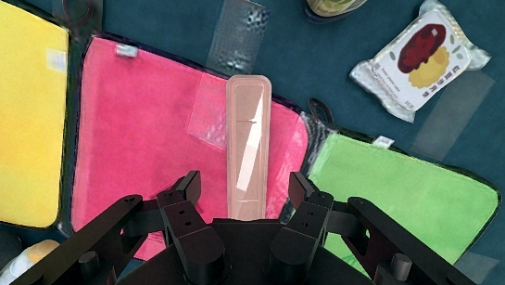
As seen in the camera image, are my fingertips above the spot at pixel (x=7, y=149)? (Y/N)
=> N.
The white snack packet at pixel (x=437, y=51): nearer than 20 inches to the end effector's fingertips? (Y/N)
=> Y.
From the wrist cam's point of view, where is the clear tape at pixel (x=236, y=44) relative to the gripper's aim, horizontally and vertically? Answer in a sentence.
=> To center the clear tape at pixel (x=236, y=44) on the tool axis, the gripper moves 0.3 inches to the left and 4.9 inches up.
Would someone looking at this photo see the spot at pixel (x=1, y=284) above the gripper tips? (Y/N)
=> N.
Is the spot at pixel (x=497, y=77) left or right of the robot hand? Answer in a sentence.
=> To line up with the spot at pixel (x=497, y=77), the gripper must shift right.
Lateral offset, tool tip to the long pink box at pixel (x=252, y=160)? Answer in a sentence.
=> The lateral move that lines the hand up with the long pink box is 0.4 inches to the right.
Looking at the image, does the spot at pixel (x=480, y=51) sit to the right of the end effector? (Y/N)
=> Y.
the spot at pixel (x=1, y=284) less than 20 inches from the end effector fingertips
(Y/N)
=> Y.
